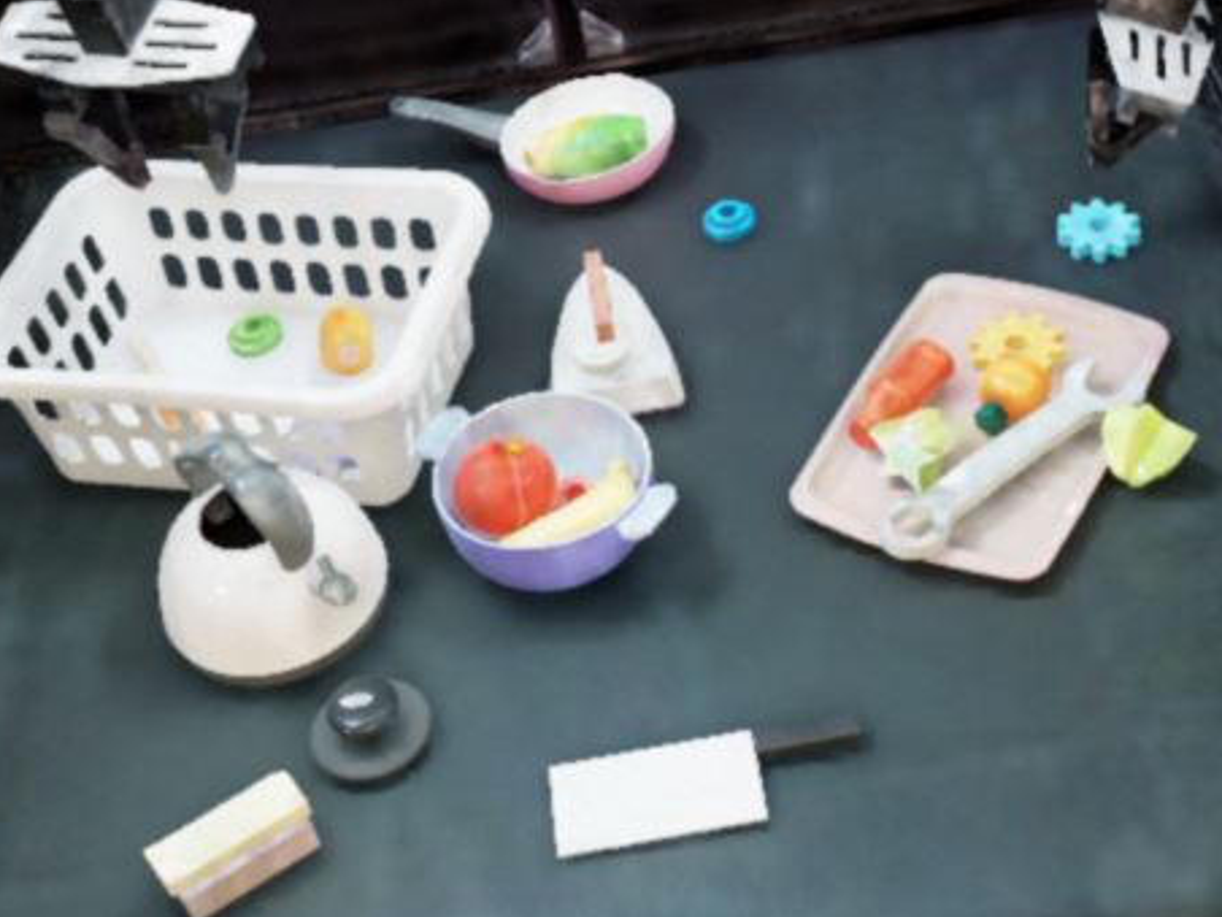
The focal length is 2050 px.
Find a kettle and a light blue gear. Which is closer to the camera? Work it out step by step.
Kettle: pixel (293, 539), depth ~ 103.9 cm
Light blue gear: pixel (1096, 217), depth ~ 126.5 cm
Comparison: 103.9 < 126.5
Closer: kettle
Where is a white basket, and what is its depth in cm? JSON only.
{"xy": [390, 390], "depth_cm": 108.2}
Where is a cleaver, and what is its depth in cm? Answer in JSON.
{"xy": [615, 796], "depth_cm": 99.0}
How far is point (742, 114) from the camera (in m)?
1.41
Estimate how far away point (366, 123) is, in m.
1.46
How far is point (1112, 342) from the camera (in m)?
1.19
